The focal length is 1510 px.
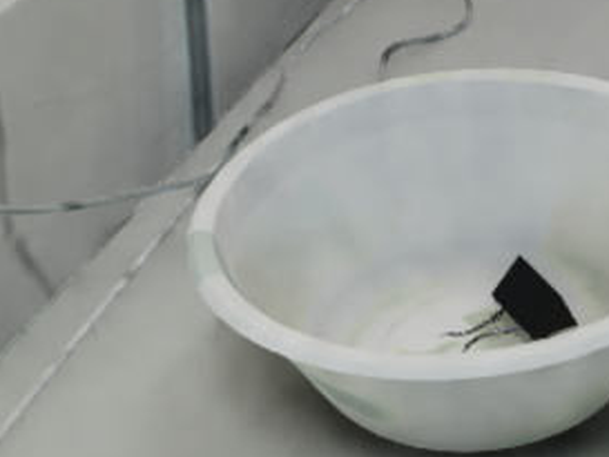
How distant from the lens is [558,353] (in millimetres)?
357

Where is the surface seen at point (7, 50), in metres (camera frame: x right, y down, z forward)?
(-0.093, -0.056, 0.471)

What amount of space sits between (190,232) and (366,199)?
76mm

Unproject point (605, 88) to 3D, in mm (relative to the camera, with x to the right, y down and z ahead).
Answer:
(91, -43, 458)

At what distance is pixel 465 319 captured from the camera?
46.1 cm

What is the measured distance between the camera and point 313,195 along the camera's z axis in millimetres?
471

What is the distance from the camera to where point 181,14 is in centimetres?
56.2

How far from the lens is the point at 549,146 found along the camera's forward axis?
47.2 cm

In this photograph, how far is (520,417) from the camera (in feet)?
1.288

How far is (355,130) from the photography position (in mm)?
478

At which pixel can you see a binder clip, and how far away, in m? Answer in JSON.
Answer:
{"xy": [518, 295], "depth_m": 0.455}

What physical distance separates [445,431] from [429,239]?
0.330 feet

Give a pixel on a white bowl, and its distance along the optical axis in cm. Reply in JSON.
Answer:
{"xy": [324, 244], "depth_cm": 47.1}

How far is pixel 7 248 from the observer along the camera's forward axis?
1.585 ft

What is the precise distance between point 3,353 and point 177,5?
5.92 inches
